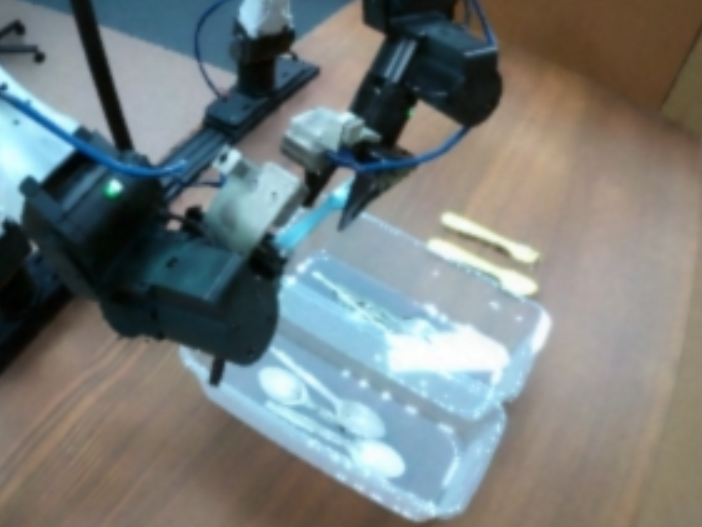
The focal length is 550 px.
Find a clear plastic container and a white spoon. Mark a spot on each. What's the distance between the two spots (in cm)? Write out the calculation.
Clear plastic container: pixel (445, 440), depth ≈ 58.3 cm
White spoon: pixel (390, 463), depth ≈ 55.3 cm
Gap across the image ≈ 6.6 cm
Depth gap = 58.3 - 55.3 = 3.0 cm
Distance = √(gap across the image² + depth gap²) = √(6.6² + 3.0²) = 7.2 cm
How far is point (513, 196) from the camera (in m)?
0.83
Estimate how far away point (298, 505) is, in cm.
52.8
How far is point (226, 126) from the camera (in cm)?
81.4
